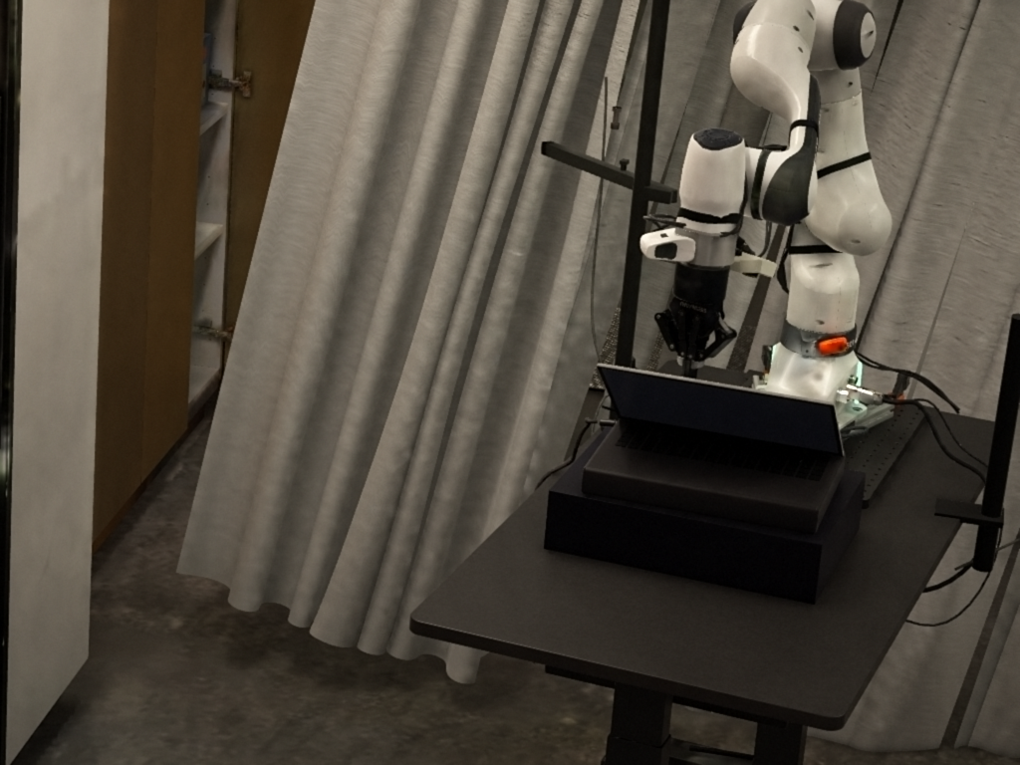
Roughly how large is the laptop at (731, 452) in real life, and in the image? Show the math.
Physical span: about 34.7 cm
Edges: (608, 432), (843, 471)
Span in pixels = sqrt((843 - 608)^2 + (471 - 432)^2) = 238 px
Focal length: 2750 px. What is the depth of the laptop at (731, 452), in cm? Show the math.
Distance = focal length * physical span / span in pixels = 2750 * 34.7 / 238 = 400.9 cm
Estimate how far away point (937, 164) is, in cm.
483.7
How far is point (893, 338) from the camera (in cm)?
495.5
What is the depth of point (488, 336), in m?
4.962
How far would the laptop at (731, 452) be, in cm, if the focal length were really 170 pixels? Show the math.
Distance = focal length * physical span / span in pixels = 170 * 34.7 / 238 = 24.8 cm
